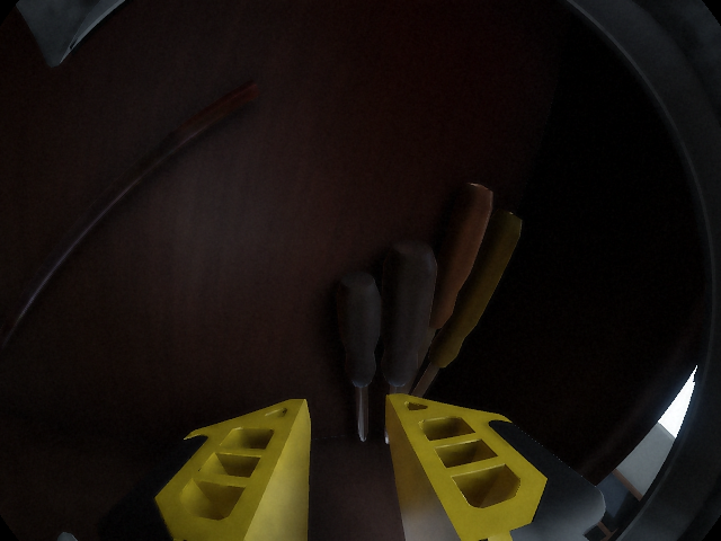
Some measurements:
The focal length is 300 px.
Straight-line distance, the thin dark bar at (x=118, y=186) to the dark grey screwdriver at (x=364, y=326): 9.1 cm.
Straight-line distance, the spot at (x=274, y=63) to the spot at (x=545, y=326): 14.4 cm.
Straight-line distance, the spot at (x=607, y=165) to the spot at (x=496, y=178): 5.3 cm.
